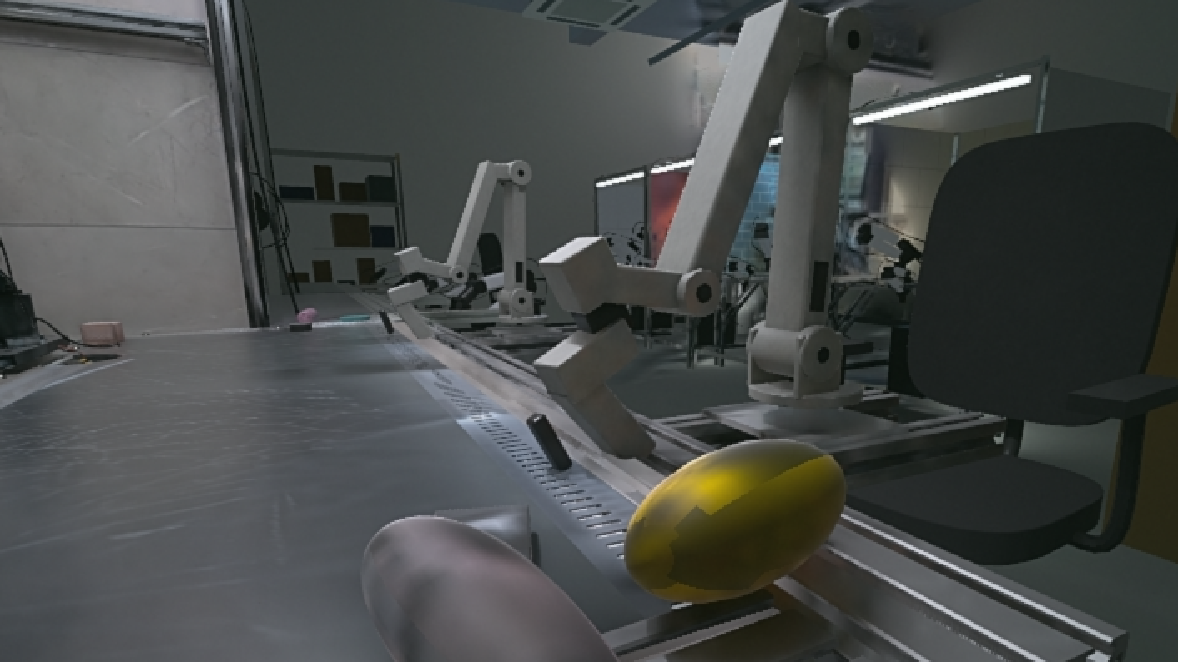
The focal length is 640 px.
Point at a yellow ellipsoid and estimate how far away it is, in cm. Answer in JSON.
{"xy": [703, 537], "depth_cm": 17.6}
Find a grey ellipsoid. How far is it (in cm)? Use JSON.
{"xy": [432, 599], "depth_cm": 15.5}
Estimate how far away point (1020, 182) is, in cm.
128.1
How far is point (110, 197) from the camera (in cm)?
101.7
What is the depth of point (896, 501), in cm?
108.2
